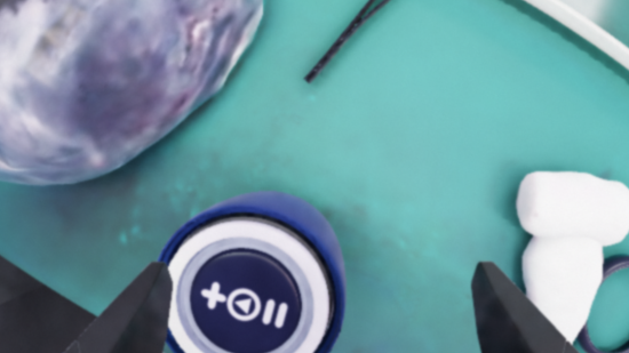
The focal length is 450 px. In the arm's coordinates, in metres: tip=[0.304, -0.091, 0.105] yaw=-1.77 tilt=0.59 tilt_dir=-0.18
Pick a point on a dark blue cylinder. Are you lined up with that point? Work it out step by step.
Dark blue cylinder: pixel (252, 273)
Going straight down, the gripper lands at: (324, 233)
Error right in the image ≈ -0.030 m
Error up in the image ≈ -0.014 m
Image right, in the arm's axes = (cos(yaw), sin(yaw)) = (cos(-1.77), sin(-1.77)) = (-0.198, -0.980)
Image up, in the arm's axes = (-sin(yaw), cos(yaw)) = (0.980, -0.198)
Move = error right × image right + error up × image up = -0.030 × (-0.198, -0.980) + (-0.014) × (0.980, -0.198) = (-0.008, 0.032) m
Target = tip + move = (0.304, -0.091) + (-0.008, 0.032) = (0.296, -0.059) m
Length of the move = √((-0.008)² + 0.032²) = 0.033 m
Lined up (within 0.02 m)? 0.033 ≥ 0.02, so no
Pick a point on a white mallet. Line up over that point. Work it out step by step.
White mallet: pixel (547, 201)
Going straight down, the gripper lands at: (324, 233)
Error right in the image ≈ 0.123 m
Error up in the image ≈ 0.012 m
Image right, in the arm's axes = (cos(yaw), sin(yaw)) = (cos(-1.77), sin(-1.77)) = (-0.198, -0.980)
Image up, in the arm's axes = (-sin(yaw), cos(yaw)) = (0.980, -0.198)
Move = error right × image right + error up × image up = 0.123 × (-0.198, -0.980) + 0.012 × (0.980, -0.198) = (-0.013, -0.123) m
Target = tip + move = (0.304, -0.091) + (-0.013, -0.123) = (0.291, -0.214) m
Length of the move = √((-0.013)² + (-0.123)²) = 0.124 m
Lined up before moving (within 0.02 m)? 0.124 ≥ 0.02, so no
